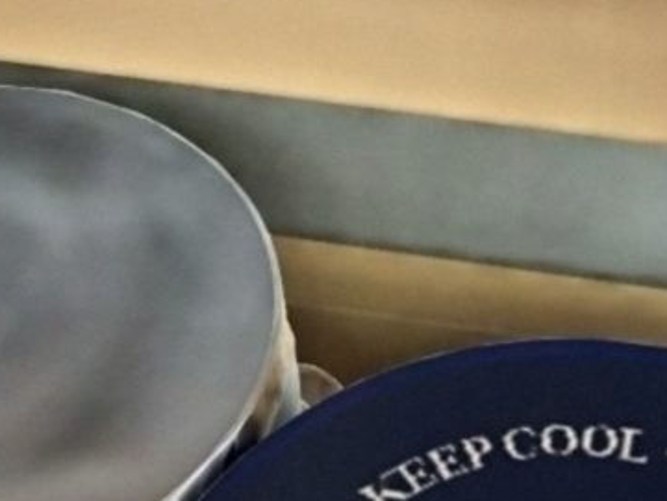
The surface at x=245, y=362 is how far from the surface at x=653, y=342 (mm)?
50 millimeters
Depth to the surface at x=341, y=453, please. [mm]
130 millimeters
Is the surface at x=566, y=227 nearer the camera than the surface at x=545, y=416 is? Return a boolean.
false
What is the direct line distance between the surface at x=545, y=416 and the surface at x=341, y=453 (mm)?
12 millimeters
